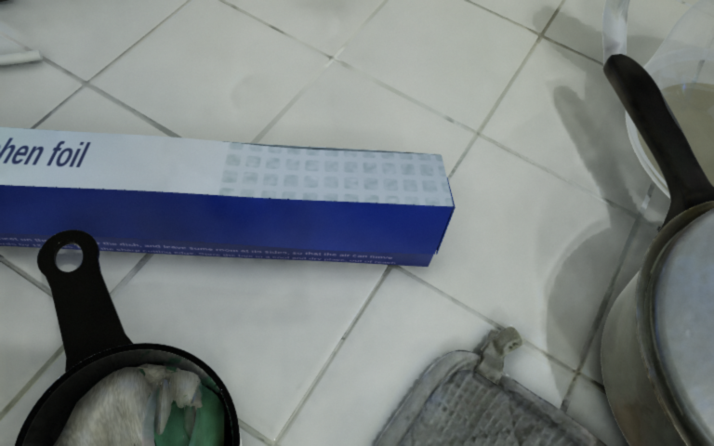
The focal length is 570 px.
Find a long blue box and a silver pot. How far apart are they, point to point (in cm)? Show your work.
Long blue box: pixel (115, 173), depth ≈ 26.4 cm
Silver pot: pixel (620, 374), depth ≈ 27.0 cm
Offset in the image plane ≈ 25.6 cm
Depth offset = 27.0 - 26.4 = 0.6 cm
Straight-line distance = √(offset in the image plane² + depth offset²) = √(25.6² + 0.6²) = 25.6 cm
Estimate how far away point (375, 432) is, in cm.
27.0
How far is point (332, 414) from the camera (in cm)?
27.2
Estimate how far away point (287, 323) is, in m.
0.292
